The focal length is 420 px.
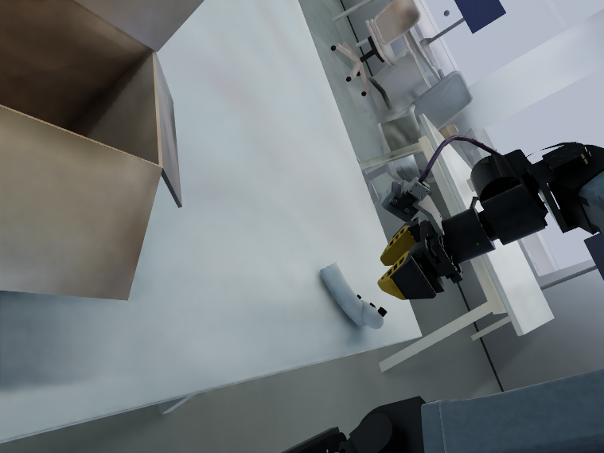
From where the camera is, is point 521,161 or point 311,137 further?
point 311,137

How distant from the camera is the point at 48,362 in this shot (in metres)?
0.283

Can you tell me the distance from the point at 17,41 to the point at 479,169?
1.644 feet

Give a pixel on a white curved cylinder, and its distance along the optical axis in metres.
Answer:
[332, 279], 0.620 metres

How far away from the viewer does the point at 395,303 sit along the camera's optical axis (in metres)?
0.833

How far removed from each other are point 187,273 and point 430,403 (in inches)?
9.93

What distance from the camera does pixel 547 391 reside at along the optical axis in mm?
307

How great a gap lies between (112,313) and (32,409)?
0.284 ft

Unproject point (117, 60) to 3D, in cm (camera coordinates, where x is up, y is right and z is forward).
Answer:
(12.3, -13.7, 31.2)

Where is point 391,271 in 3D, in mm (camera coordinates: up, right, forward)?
(-55, 110, 513)

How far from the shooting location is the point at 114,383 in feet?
1.025

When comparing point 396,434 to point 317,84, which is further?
point 317,84

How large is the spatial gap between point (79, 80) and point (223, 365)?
0.906 ft

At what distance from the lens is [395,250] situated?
57.8cm

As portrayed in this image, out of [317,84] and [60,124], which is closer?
[60,124]

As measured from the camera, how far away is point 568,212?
461 millimetres

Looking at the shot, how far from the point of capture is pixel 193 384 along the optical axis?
0.369 m

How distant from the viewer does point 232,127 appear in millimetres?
608
